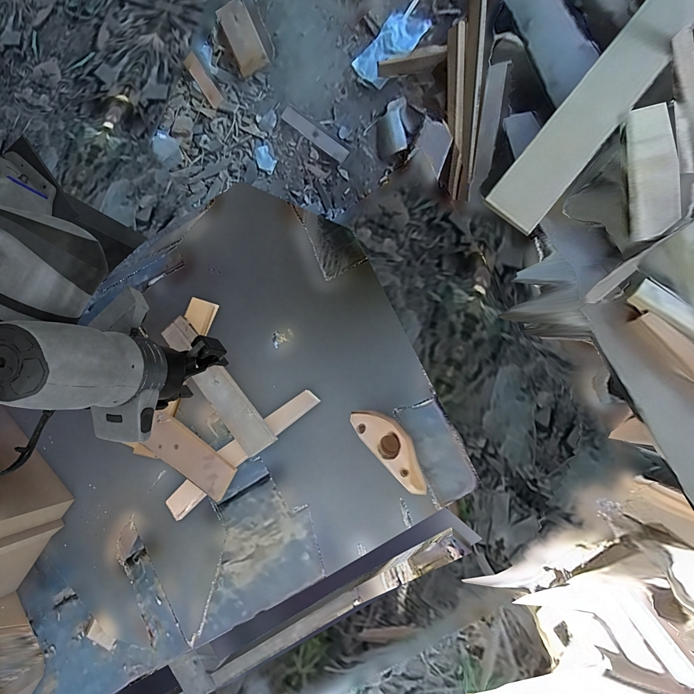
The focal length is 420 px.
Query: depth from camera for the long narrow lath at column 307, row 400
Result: 27.0 inches.
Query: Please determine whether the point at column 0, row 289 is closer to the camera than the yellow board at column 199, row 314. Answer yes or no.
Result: Yes.
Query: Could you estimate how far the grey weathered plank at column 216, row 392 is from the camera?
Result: 27.5 inches.
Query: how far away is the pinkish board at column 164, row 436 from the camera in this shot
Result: 28.2 inches.
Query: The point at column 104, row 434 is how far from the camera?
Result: 20.0 inches.
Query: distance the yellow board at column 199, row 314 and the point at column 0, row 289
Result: 13.5 inches.
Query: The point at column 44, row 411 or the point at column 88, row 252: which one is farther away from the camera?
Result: The point at column 44, row 411.
